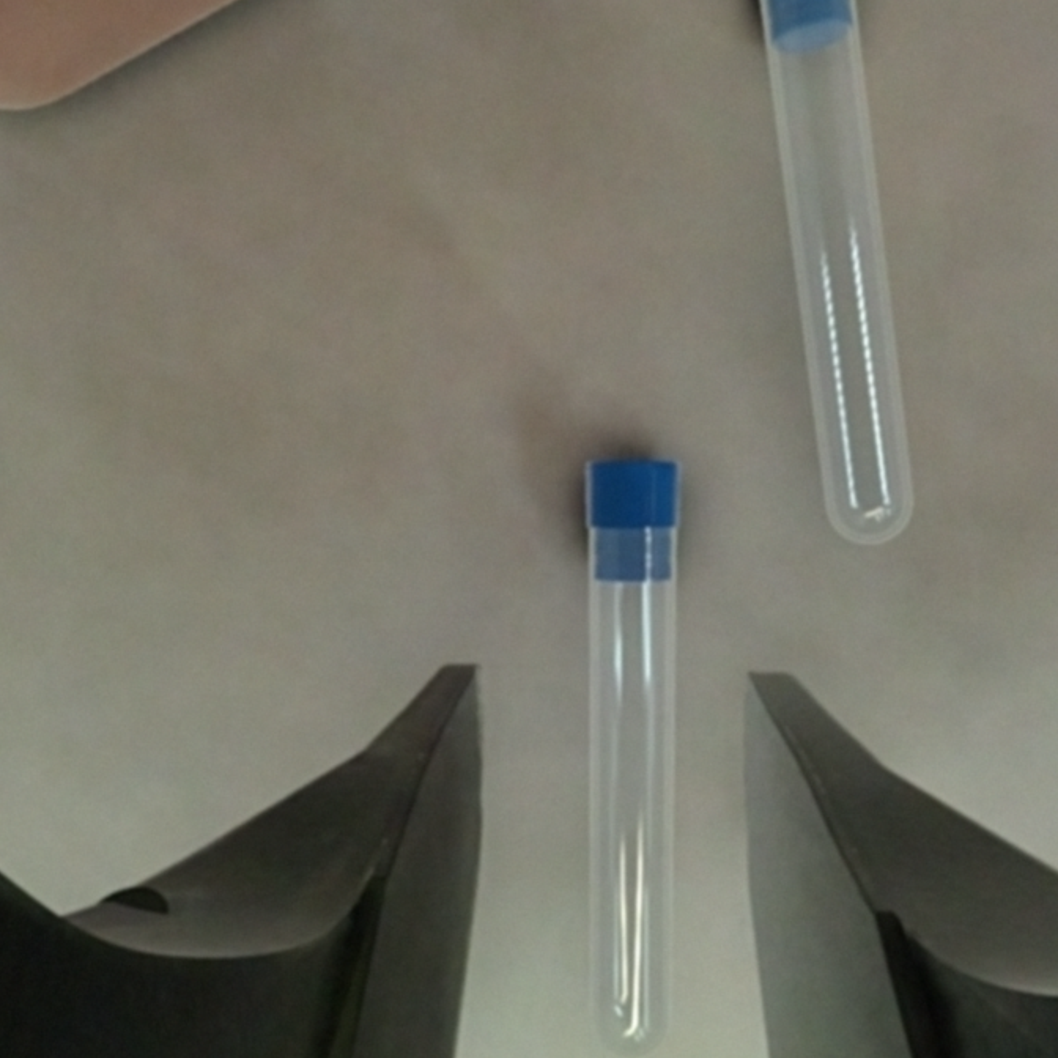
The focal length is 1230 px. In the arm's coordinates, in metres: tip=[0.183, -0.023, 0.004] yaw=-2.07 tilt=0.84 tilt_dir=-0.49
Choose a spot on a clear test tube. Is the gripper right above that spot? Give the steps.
Clear test tube: pixel (628, 680)
Where the gripper would land: (615, 637)
Error right in the picture ≈ 0.001 m
Error up in the picture ≈ -0.006 m
Picture right, in the arm's axes = (cos(yaw), sin(yaw)) = (cos(-2.07), sin(-2.07)) = (-0.479, -0.878)
Picture up, in the arm's axes = (-sin(yaw), cos(yaw)) = (0.878, -0.479)
Move = error right · picture right + error up · picture up = 0.001 · (-0.479, -0.878) + (-0.006) · (0.878, -0.479) = (-0.006, 0.002) m
Goal = tip + move = (0.183, -0.023) + (-0.006, 0.002) = (0.177, -0.021) m
Length of the move = √((-0.006)² + 0.002²) = 0.006 m
Lined up (within 0.02 m)? 0.006 < 0.02, so yes
